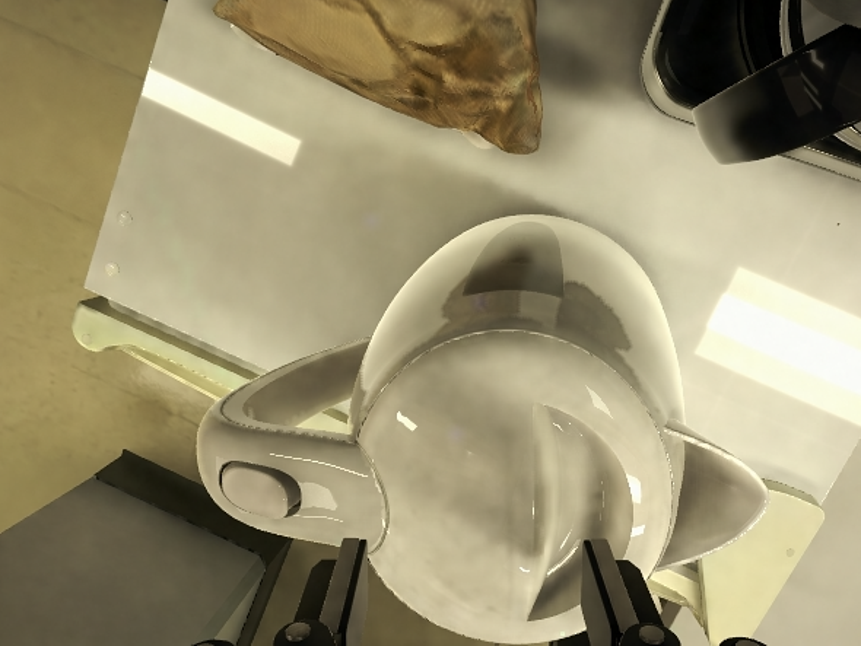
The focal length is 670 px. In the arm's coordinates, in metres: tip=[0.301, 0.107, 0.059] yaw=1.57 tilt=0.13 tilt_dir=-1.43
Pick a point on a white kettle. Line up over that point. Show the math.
White kettle: at (558, 378)
Spot straight below the gripper: (477, 547)
Gap right in the image ≈ 0.023 m
Gap up in the image ≈ 0.050 m
Image right, in the arm's axes = (cos(yaw), sin(yaw)) = (cos(1.57), sin(1.57)) = (0.001, 1.000)
Image up, in the arm's axes = (-sin(yaw), cos(yaw)) = (-1.000, 0.001)
Move = gap right × image right + gap up × image up = 0.023 × (0.001, 1.000) + 0.050 × (-1.000, 0.001) = (-0.050, 0.023) m
Target = tip + move = (0.301, 0.107) + (-0.050, 0.023) = (0.251, 0.130) m
Distance to move = √((-0.050)² + 0.023²) = 0.055 m
Lined up before moving (within 0.02 m)? 0.055 ≥ 0.02, so no
